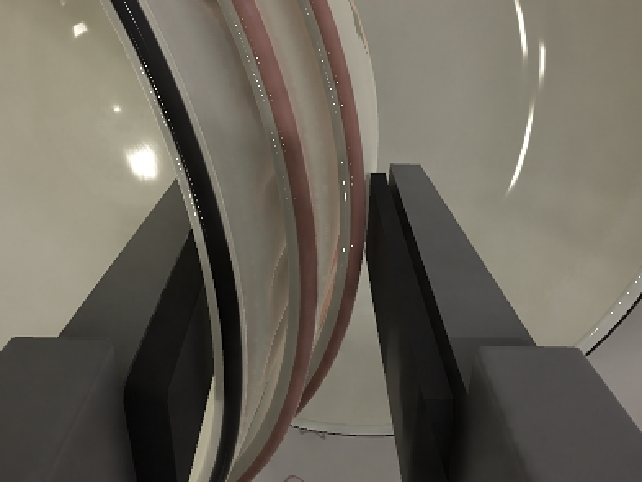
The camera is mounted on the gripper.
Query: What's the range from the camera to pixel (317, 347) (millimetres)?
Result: ~82 mm
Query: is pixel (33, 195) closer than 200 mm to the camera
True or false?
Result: true
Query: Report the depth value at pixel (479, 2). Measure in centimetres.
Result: ~14.0 cm
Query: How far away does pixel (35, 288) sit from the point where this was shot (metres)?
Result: ~0.131 m
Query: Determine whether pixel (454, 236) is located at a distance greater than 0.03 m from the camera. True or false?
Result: true
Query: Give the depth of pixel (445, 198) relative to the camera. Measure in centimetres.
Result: ~16.3 cm
